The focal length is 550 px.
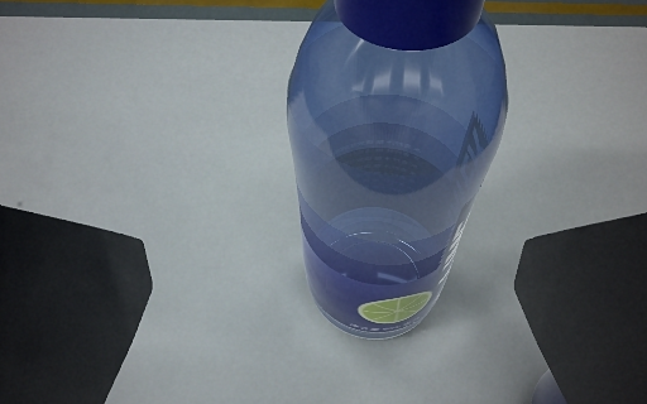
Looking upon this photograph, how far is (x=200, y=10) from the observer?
169.1 centimetres

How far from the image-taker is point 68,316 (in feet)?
0.234

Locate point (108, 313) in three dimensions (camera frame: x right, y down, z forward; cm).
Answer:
(-3.3, 1.7, 8.3)

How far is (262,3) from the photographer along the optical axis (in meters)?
1.704

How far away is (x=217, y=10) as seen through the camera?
1.689 m

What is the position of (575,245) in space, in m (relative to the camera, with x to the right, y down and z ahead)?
(0.036, 0.006, 0.079)

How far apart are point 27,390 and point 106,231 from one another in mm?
26

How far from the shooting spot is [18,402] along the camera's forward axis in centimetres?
6.1

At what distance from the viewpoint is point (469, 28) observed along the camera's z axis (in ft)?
0.472

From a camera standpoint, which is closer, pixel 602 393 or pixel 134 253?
pixel 602 393

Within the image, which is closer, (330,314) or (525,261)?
(525,261)

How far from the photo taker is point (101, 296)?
0.081 metres

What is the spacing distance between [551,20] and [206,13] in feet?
3.413

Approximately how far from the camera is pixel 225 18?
5.473ft

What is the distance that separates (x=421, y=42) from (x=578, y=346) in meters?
0.087

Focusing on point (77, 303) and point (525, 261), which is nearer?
point (77, 303)

